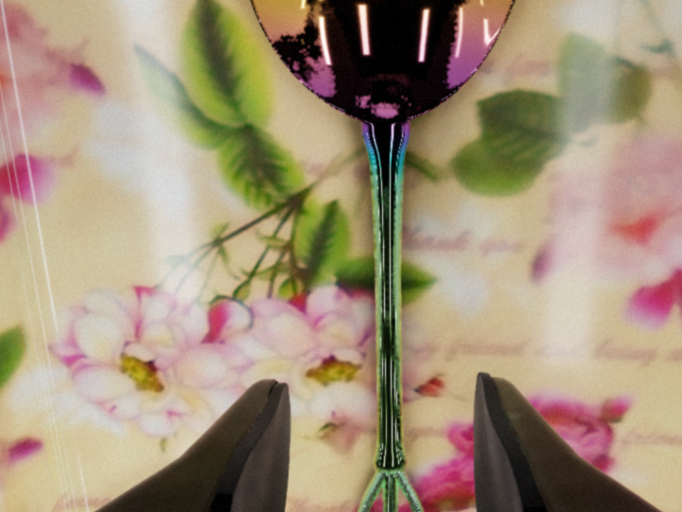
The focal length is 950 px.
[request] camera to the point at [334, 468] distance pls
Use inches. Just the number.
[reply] 8.0
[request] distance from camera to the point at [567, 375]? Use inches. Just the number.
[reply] 7.4
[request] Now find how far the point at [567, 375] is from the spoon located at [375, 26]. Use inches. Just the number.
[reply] 3.2
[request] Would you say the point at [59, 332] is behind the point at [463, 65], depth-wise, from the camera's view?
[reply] yes
